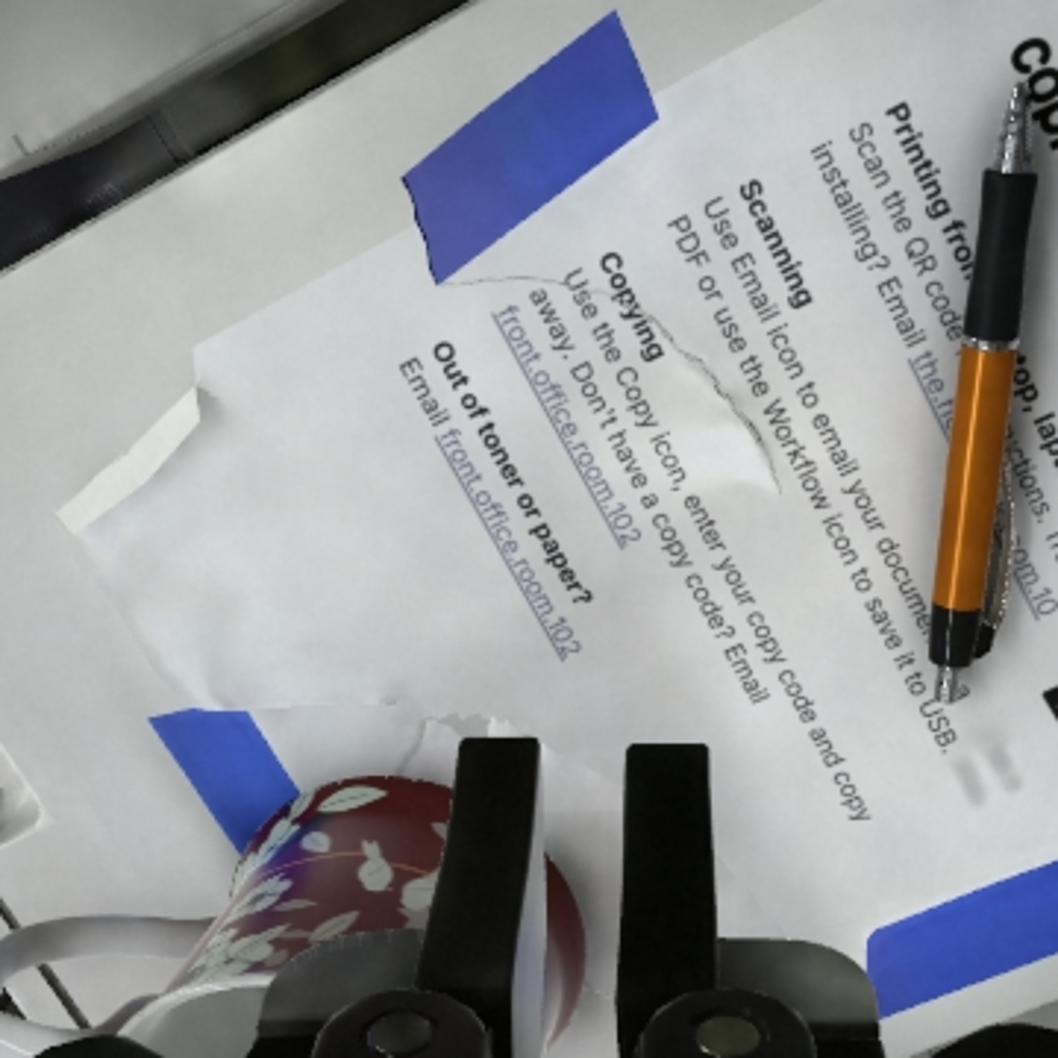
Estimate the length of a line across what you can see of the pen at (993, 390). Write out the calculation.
Actual span ≈ 12.9 cm
Opposite edges: (963, 666), (1027, 82)
Span in the image = √((1027 − 963)² + (666 − 82)²) = 587 px
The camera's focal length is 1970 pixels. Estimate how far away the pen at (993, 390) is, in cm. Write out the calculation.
Distance = focal length × actual span ÷ span in the image = 1970 × 12.9 ÷ 587 = 43.3 cm
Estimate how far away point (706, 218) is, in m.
0.430
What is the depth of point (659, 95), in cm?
42.2
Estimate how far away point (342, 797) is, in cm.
48.2
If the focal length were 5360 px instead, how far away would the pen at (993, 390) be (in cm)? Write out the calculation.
Distance = focal length × actual span ÷ span in the image = 5360 × 12.9 ÷ 587 = 117.8 cm
